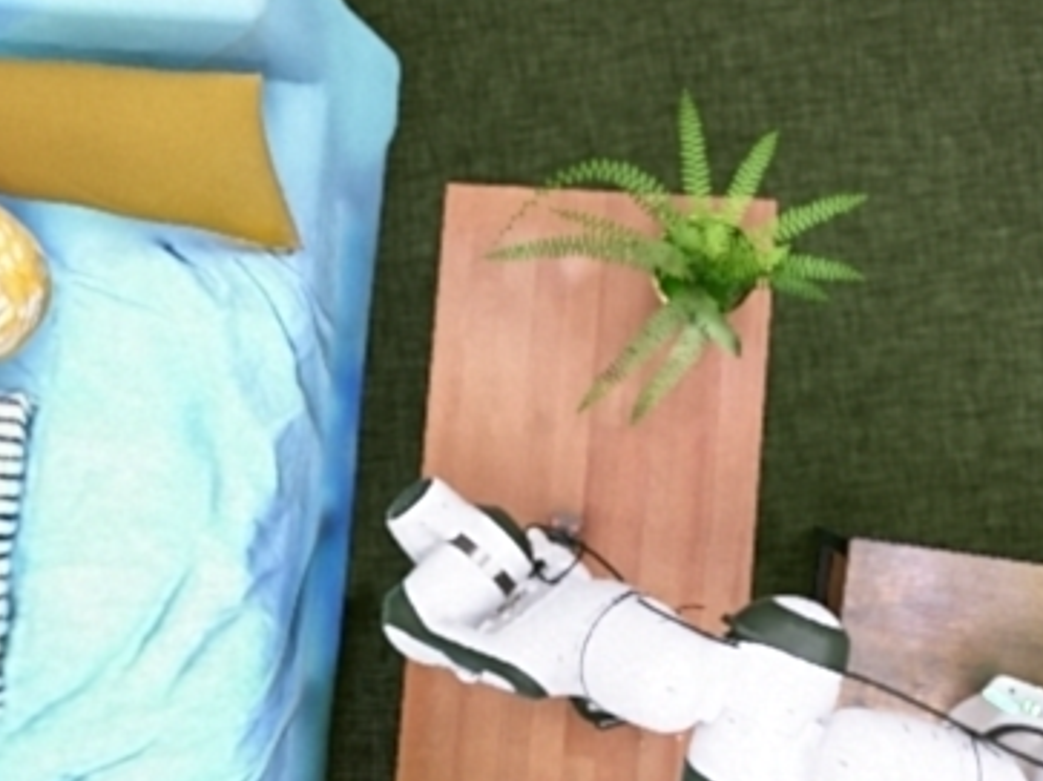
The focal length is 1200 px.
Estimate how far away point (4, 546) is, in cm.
163.1
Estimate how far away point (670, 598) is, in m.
1.61
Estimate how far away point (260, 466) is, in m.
1.70
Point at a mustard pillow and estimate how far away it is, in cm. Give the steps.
Position in the image: (205, 136)
Opposite edges: (83, 209), (96, 63)
Size in the image = √((96 - 83)² + (209 - 63)²) = 147 px
Physical size ≈ 20.5 cm
Distance from the camera = focal length × physical size / size in the image = 1200 × 20.5 / 147 = 167.3 cm
